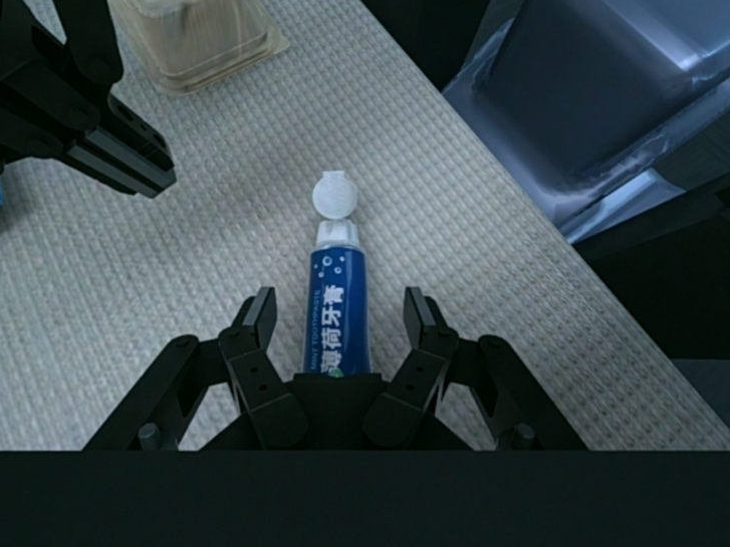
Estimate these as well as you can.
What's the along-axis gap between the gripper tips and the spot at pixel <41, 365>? 2.1 centimeters.
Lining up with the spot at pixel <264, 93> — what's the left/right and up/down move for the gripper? 6.8 centimeters to the left / 10.8 centimeters up.
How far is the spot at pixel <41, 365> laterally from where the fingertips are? 20.5 centimeters to the left.
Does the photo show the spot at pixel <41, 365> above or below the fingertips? Below.
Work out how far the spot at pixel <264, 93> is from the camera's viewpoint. 29.0 centimeters.
